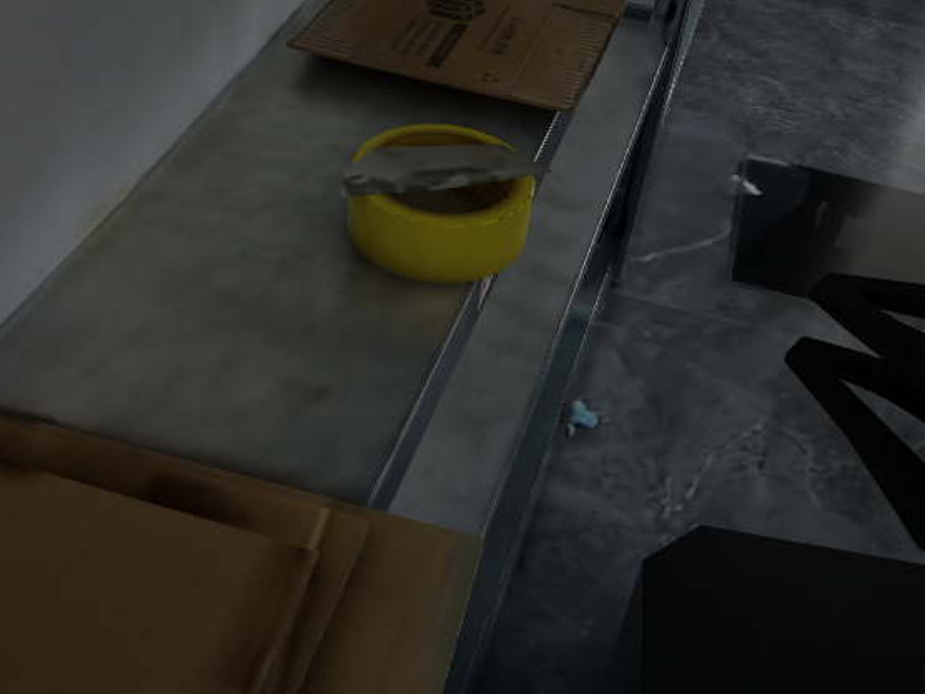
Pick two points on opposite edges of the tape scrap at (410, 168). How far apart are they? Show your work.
Physical size ≈ 10.0 cm
Edges: (344, 174), (528, 159)
Size in the image = sqrt((528 - 344)^2 + (174 - 159)^2) = 185 px
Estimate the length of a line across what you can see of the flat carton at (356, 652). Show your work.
Physical size ≈ 2.4 cm
Edges: (321, 639), (384, 662)
Size in the image = sqrt((384 - 321)^2 + (662 - 639)^2) = 67 px
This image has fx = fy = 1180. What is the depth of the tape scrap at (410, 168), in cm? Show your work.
Depth = focal length * physical size / size in the image = 1180 * 10.0 / 185 = 63.8 cm
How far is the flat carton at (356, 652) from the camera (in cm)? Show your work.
Depth = focal length * physical size / size in the image = 1180 * 2.4 / 67 = 42.3 cm
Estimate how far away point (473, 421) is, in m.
1.094
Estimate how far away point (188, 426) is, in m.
0.514
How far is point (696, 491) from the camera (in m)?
1.644
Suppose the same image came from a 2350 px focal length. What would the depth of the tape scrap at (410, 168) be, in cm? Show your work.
Depth = focal length * physical size / size in the image = 2350 * 10.0 / 185 = 127.0 cm
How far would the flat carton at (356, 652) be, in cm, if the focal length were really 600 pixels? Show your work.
Depth = focal length * physical size / size in the image = 600 * 2.4 / 67 = 21.5 cm
